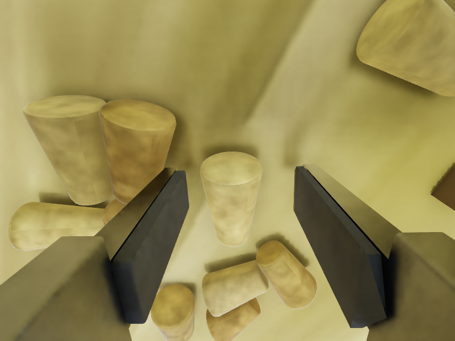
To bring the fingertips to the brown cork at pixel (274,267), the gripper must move 0.02 metres to the right, 0.04 metres down and 0.01 metres forward.
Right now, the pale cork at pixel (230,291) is 0.06 metres from the gripper tips.
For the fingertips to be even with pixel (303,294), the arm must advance 0.01 metres.
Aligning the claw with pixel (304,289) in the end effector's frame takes 0.03 metres to the right and 0.06 metres down.
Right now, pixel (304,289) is 0.07 metres from the gripper tips.
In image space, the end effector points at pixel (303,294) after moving down.
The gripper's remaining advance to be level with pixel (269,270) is 0.01 metres.
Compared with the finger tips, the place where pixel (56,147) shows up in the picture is higher.
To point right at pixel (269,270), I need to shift 0.01 metres to the right and 0.05 metres down.
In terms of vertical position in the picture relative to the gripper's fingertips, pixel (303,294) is further down.
